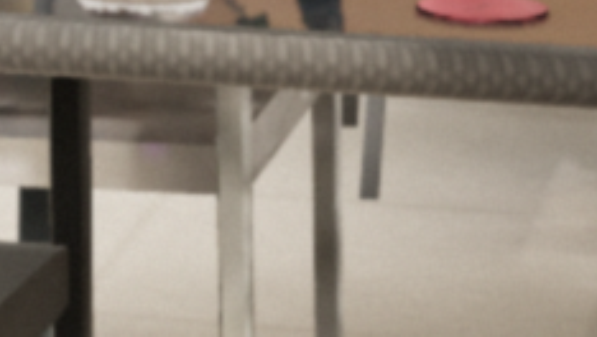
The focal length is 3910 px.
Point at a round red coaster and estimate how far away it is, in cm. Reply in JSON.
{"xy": [455, 6], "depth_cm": 274.1}
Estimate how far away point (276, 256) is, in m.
4.794
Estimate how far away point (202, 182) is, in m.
3.716
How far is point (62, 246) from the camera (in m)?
3.348
